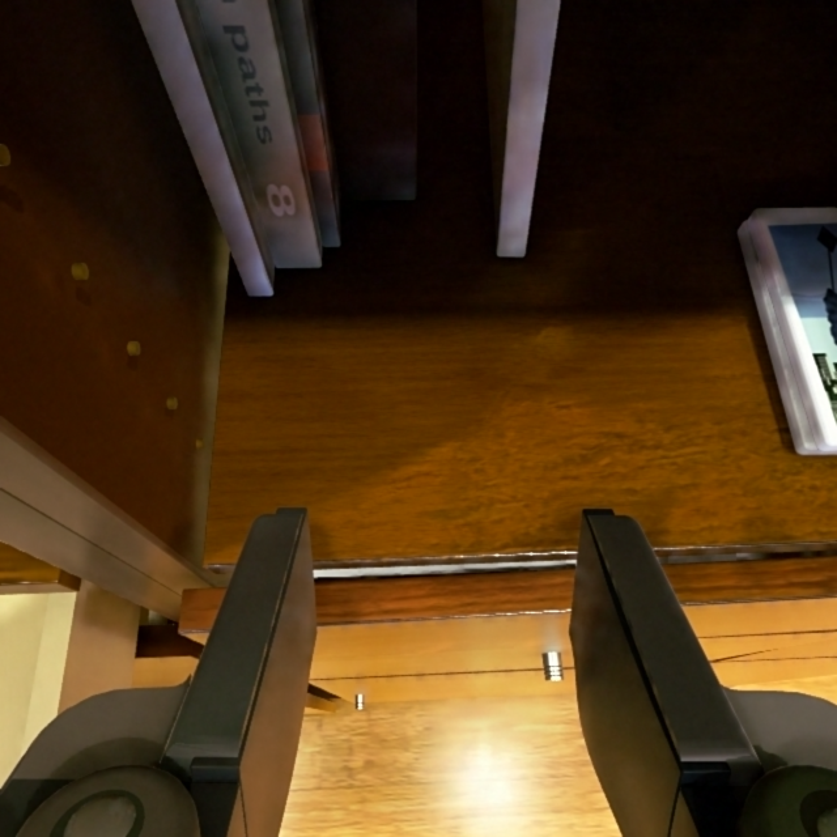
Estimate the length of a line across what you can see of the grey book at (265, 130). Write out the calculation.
Real size ≈ 2.1 cm
Opposite edges: (237, 139), (297, 121)
Size in the image = √((297 − 237)² + (139 − 121)²) = 63 px
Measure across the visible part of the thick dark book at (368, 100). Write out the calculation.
Real size ≈ 3.3 cm
Opposite edges: (326, 100), (415, 100)
Size in the image = 415 − 326 = 89 px
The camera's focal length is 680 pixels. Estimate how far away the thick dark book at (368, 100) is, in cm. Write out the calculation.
Distance = focal length × real size ÷ size in the image = 680 × 3.3 ÷ 89 = 25.2 cm
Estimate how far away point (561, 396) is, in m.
0.27
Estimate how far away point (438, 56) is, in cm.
34.2
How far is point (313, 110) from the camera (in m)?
0.23
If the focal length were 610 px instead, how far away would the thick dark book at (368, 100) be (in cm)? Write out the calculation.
Distance = focal length × real size ÷ size in the image = 610 × 3.3 ÷ 89 = 22.6 cm
